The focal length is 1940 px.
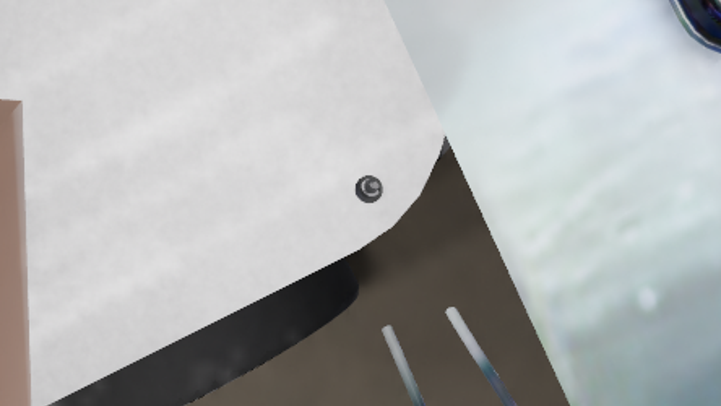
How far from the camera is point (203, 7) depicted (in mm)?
873

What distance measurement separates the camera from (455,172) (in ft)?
4.108

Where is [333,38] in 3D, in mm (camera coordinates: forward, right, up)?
(868, -12, 73)

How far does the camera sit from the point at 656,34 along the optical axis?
493 millimetres

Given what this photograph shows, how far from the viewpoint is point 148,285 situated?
0.894 meters

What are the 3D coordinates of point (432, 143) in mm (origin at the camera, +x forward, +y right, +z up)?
(869, 32, 27)

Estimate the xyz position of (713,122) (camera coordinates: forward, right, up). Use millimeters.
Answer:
(494, 90, 21)

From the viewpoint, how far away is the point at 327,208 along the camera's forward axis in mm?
879

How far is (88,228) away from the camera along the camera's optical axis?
0.893 m

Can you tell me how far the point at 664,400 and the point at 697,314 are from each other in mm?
25

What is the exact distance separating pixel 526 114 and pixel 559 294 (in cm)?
4.8

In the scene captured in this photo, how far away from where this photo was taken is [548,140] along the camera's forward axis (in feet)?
1.640

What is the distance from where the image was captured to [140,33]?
2.880 feet

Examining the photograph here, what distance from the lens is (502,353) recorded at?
1265 mm
